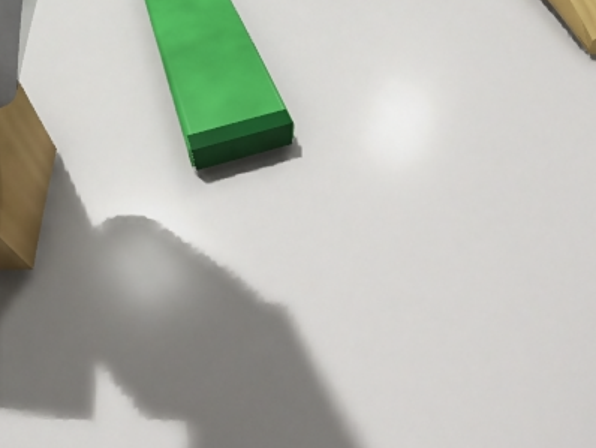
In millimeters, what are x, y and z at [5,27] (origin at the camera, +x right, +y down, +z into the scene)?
(-47, -31, 62)

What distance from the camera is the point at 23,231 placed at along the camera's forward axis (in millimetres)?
121

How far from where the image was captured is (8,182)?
113mm

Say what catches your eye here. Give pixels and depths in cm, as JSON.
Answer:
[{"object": "long green flat bar", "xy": [190, 2], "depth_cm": 17.2}]

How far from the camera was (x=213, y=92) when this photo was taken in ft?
0.49

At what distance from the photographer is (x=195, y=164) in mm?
143

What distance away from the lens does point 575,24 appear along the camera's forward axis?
0.595 feet

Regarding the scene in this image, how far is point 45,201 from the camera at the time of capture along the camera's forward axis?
0.453 ft

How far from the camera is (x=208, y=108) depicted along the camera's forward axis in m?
0.14

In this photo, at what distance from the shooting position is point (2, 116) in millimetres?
109
